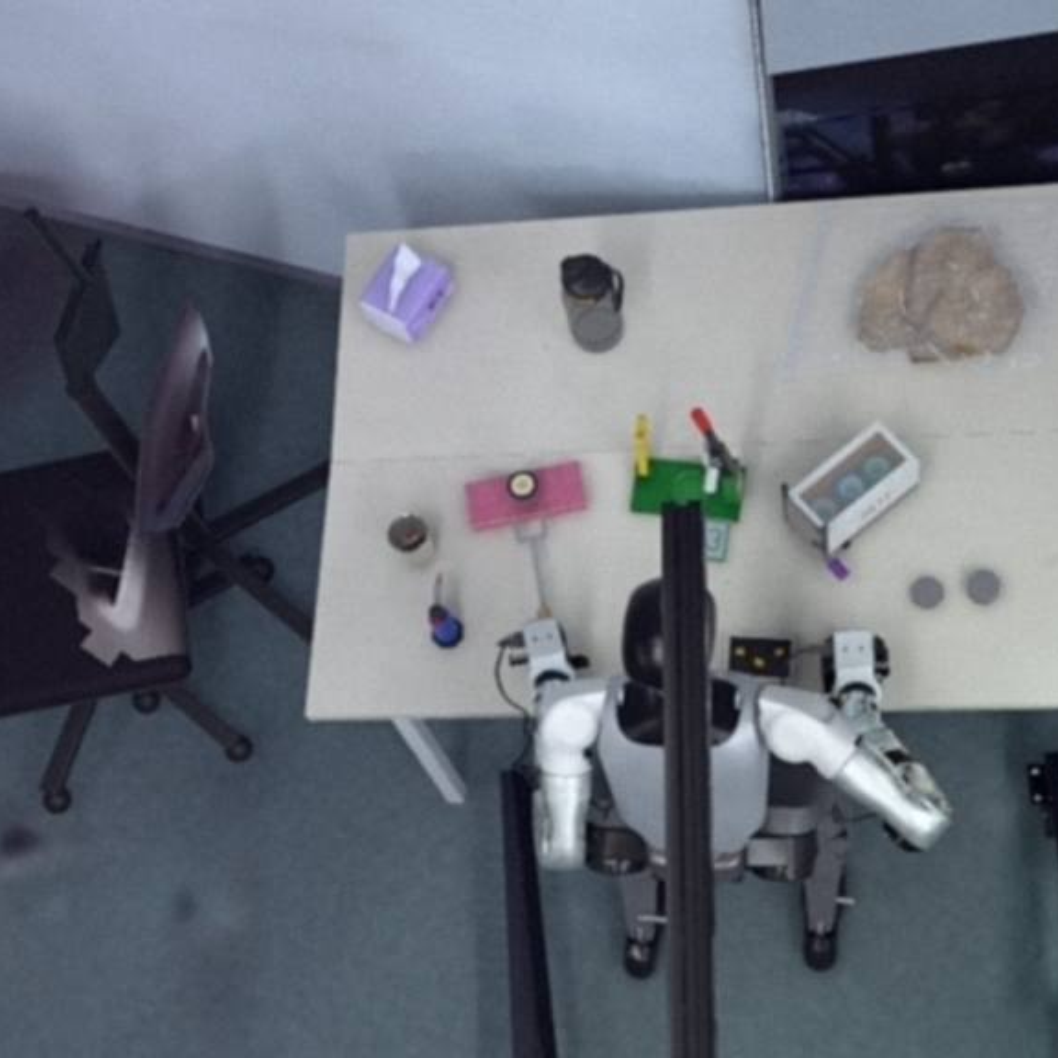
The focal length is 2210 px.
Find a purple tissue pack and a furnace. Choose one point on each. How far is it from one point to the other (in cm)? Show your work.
Purple tissue pack: at (405, 311), depth ≈ 329.9 cm
Furnace: at (875, 472), depth ≈ 305.4 cm
Offset in the image plane ≈ 70.4 cm
Depth offset = 329.9 - 305.4 = 24.5 cm
Straight-line distance = √(offset in the image plane² + depth offset²) = √(70.4² + 24.5²) = 74.5 cm
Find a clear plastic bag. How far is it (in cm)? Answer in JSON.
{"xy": [954, 309], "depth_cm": 315.3}
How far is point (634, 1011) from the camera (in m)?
3.689
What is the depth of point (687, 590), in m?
2.047
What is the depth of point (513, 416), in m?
3.279
